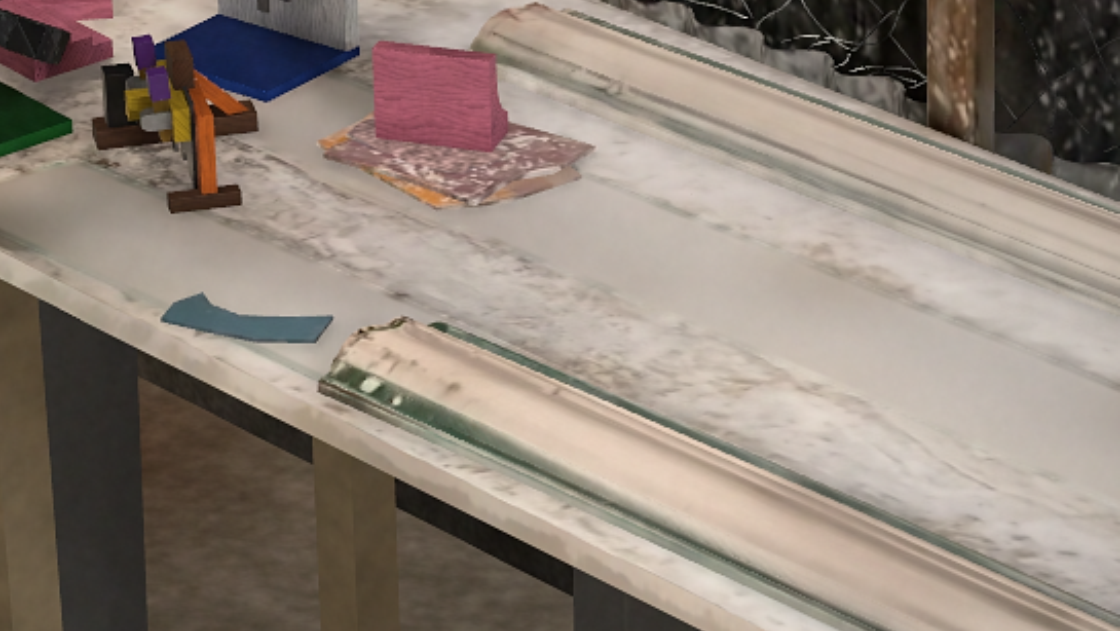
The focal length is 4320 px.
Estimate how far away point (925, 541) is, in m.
2.587
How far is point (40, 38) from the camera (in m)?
3.217
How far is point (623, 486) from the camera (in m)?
2.672
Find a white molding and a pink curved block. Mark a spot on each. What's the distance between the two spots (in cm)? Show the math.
White molding: pixel (936, 623), depth ≈ 251.3 cm
Pink curved block: pixel (405, 95), depth ≈ 314.3 cm
Offset in the image plane ≈ 45.6 cm
Depth offset = 314.3 - 251.3 = 63.0 cm
Total distance = √(offset in the image plane² + depth offset²) = √(45.6² + 63.0²) = 77.8 cm
